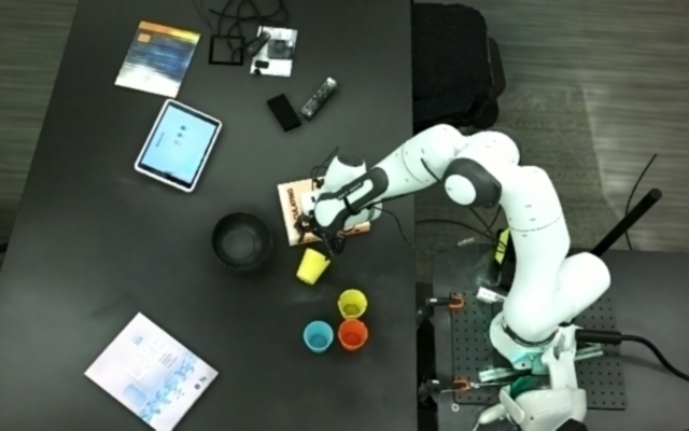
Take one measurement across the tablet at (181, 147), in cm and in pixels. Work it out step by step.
Real span ≈ 18.4 cm
Edge pixels: (150, 133), (206, 158)
Apparent span = √((206 - 150)² + (158 - 133)²) = 61 px
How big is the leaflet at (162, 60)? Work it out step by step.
Real span ≈ 21.2 cm
Edge pixels: (130, 48), (186, 70)
Apparent span = √((186 - 130)² + (70 - 48)²) = 60 px
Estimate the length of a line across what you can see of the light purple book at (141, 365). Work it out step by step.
Real span ≈ 28.6 cm
Edge pixels: (111, 342), (191, 405)
Apparent span = √((191 - 111)² + (405 - 342)²) = 102 px
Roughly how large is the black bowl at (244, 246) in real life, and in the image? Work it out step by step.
Real span ≈ 17.0 cm
Edge pixels: (211, 241), (271, 241)
Apparent span = 271 - 211 = 60 px
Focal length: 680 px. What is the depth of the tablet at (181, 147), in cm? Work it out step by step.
Distance from the camera = focal length · real span / apparent span = 680 · 18.4 / 61 = 205.1 cm
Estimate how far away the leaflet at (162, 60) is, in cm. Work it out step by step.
Distance from the camera = focal length · real span / apparent span = 680 · 21.2 / 60 = 240.3 cm
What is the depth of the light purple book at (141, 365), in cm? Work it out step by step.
Distance from the camera = focal length · real span / apparent span = 680 · 28.6 / 102 = 190.7 cm
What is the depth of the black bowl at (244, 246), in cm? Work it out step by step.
Distance from the camera = focal length · real span / apparent span = 680 · 17.0 / 60 = 192.7 cm
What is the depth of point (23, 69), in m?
3.131
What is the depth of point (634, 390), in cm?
179.4
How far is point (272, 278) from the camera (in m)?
1.987
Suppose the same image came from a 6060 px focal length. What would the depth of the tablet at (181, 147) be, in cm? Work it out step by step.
Distance from the camera = focal length · real span / apparent span = 6060 · 18.4 / 61 = 1827.9 cm
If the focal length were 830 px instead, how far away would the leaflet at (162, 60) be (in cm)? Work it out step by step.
Distance from the camera = focal length · real span / apparent span = 830 · 21.2 / 60 = 293.3 cm
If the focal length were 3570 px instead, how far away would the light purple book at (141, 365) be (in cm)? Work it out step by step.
Distance from the camera = focal length · real span / apparent span = 3570 · 28.6 / 102 = 1001.0 cm
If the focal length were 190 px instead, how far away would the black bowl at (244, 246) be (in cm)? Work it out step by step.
Distance from the camera = focal length · real span / apparent span = 190 · 17.0 / 60 = 53.8 cm
